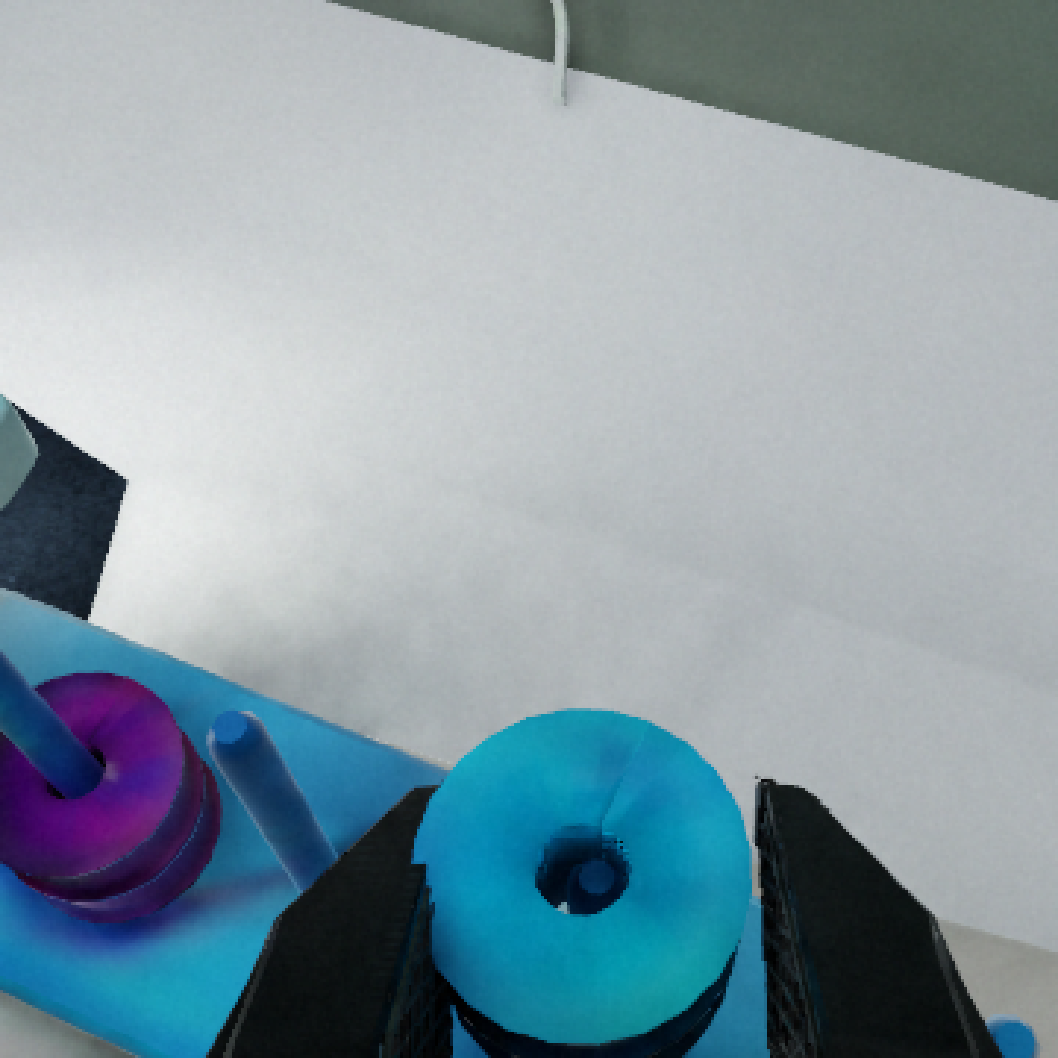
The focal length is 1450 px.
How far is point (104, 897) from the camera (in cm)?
13.9
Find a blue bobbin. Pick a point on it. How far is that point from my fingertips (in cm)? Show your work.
Where the fingertips would meet: at (587, 803), depth ~ 10.0 cm
Blue bobbin: at (515, 944), depth ~ 8.5 cm
Ahead = object depth - fingertip depth = 8.5 - 10.0 = -1.5 cm
Right of the fingertips ~ -0.4 cm
Down from the fingertips ~ 0.5 cm
Straight-line distance = sqrt(ahead**2 + right**2 + down**2) = sqrt((-1.5)**2 + (-0.4)**2 + 0.5**2) = 1.6 cm
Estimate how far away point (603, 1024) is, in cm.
8.2
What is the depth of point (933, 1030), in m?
0.070
